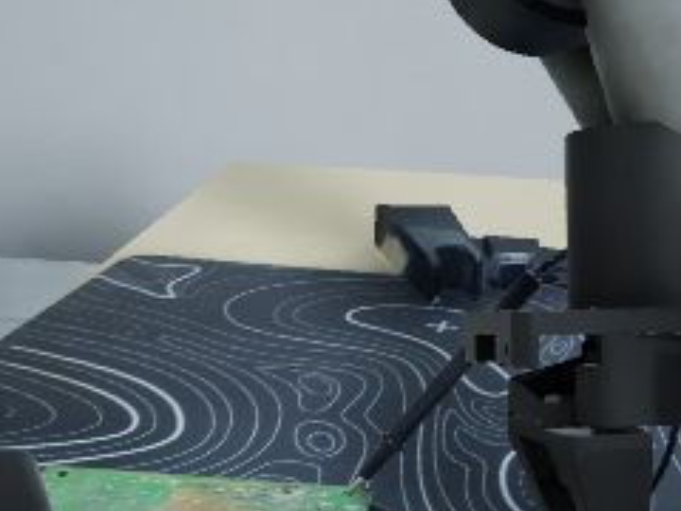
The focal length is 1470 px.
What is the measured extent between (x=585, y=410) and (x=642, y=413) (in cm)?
1.4

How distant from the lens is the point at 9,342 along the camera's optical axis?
773mm

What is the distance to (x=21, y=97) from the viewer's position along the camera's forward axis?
5.986 feet

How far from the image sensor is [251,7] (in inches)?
68.52

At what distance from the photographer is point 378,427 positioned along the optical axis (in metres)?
0.67

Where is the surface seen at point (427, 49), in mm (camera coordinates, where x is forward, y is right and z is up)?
(1714, 102, 241)

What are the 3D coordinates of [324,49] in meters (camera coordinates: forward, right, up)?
(1.737, -0.018, 0.243)

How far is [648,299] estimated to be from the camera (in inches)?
13.67

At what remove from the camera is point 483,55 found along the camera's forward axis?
67.03 inches

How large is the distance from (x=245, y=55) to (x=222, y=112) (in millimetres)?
75

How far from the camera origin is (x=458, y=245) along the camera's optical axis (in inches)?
34.04

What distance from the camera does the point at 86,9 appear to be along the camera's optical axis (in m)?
1.78

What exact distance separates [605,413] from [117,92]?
151.9 cm
